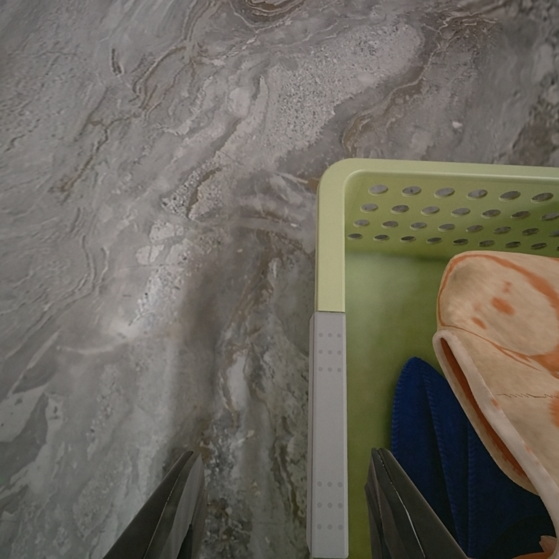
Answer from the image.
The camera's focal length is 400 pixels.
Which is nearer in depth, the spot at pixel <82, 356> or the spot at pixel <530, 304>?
The spot at pixel <530, 304>.

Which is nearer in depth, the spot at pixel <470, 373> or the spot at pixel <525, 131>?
The spot at pixel <470, 373>.

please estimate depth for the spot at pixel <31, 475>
20 cm.

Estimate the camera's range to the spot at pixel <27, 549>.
19 cm.

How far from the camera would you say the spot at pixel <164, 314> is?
23 cm.

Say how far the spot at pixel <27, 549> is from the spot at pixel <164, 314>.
13 cm.

